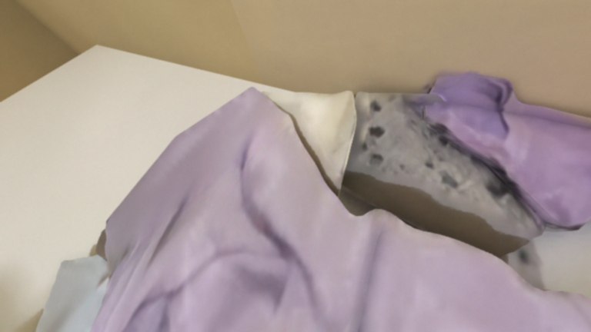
In this picture, how far from the camera is pixel (238, 290)? In meters, please. Tell me briefly. Roughly 0.065 m.
Compared with pixel (181, 275), is the purple cloth at (552, 146) closer to the camera? True or false? false
Depth reading at pixel (417, 126)? In meters, please. Tell me briefly. Estimated at 0.143 m.
How far into the scene is pixel (238, 323), counting from the camera? In meters, please. Answer in a sentence. The depth is 0.058 m.
Depth reading at pixel (129, 250)? In meters, please. Answer in a sentence. It's about 0.095 m away.
whats closer to the camera pixel (353, 153) or pixel (240, 192)
Answer in a sentence. Pixel (240, 192) is nearer.
